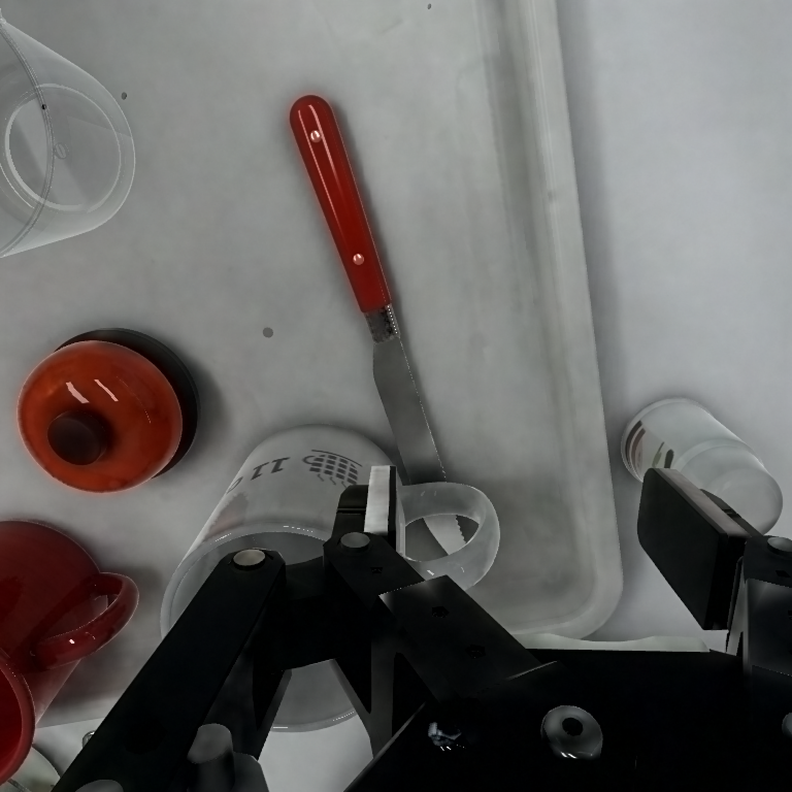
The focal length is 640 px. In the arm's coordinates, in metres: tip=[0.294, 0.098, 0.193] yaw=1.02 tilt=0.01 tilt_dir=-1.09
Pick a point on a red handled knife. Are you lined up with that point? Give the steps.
Red handled knife: pixel (375, 297)
Going straight down, the gripper lands at: (469, 376)
Offset right in the image: about -0.042 m
Offset up in the image: about 0.036 m
Image right, in the arm's axes = (cos(yaw), sin(yaw)) = (cos(1.02), sin(1.02)) = (0.523, 0.852)
Image up, in the arm's axes = (-sin(yaw), cos(yaw)) = (-0.852, 0.523)
Move = offset right * image right + offset up * image up = -0.042 * (0.523, 0.852) + 0.036 * (-0.852, 0.523) = (-0.053, -0.017) m
New position = tip + move = (0.294, 0.098) + (-0.053, -0.017) = (0.241, 0.081) m
Distance to move = sqrt((-0.053)^2 + (-0.017)^2) = 0.056 m
Lined up (within 0.02 m)? 0.056 >= 0.02, so no
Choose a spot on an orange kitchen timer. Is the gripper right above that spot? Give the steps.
Orange kitchen timer: pixel (108, 402)
Going straight down, the gripper lands at: (469, 376)
Offset right in the image: about -0.145 m
Offset up in the image: about -0.002 m
Image right, in the arm's axes = (cos(yaw), sin(yaw)) = (cos(1.02), sin(1.02)) = (0.523, 0.852)
Image up, in the arm's axes = (-sin(yaw), cos(yaw)) = (-0.852, 0.523)
Move = offset right * image right + offset up * image up = -0.145 * (0.523, 0.852) + (-0.002) * (-0.852, 0.523) = (-0.074, -0.125) m
New position = tip + move = (0.294, 0.098) + (-0.074, -0.125) = (0.220, -0.027) m
Distance to move = sqrt((-0.074)^2 + (-0.125)^2) = 0.145 m
Lined up (within 0.02 m)? 0.145 >= 0.02, so no
